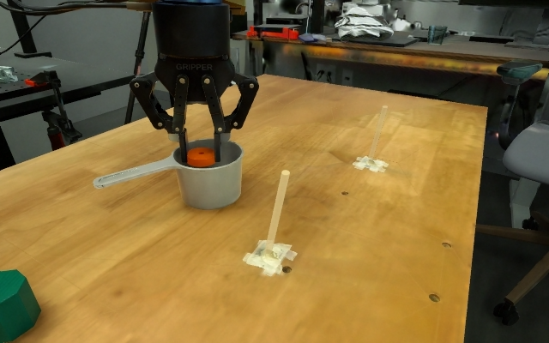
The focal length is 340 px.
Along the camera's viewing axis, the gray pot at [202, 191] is 392 mm out.
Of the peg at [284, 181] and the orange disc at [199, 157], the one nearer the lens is the peg.
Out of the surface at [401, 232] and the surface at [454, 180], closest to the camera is the surface at [401, 232].
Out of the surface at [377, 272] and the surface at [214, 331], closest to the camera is the surface at [214, 331].
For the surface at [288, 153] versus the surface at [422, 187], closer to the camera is the surface at [422, 187].
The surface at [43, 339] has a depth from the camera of 258 mm.
